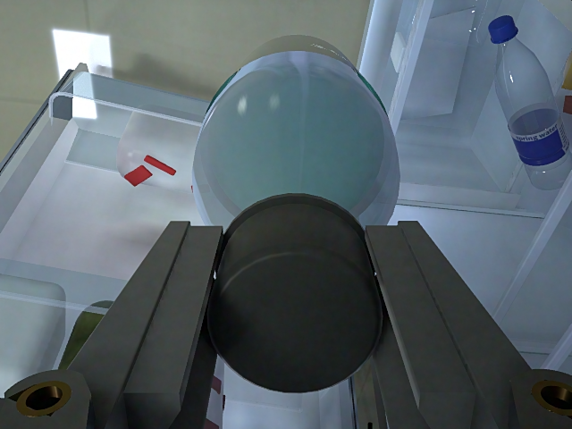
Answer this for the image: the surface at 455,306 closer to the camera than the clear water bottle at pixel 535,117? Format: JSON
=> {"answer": true}
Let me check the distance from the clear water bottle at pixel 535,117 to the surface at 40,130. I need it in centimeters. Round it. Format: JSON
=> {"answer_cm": 71}
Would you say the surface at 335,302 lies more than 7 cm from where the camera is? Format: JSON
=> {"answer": true}
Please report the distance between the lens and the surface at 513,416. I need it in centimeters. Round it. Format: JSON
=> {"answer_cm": 6}
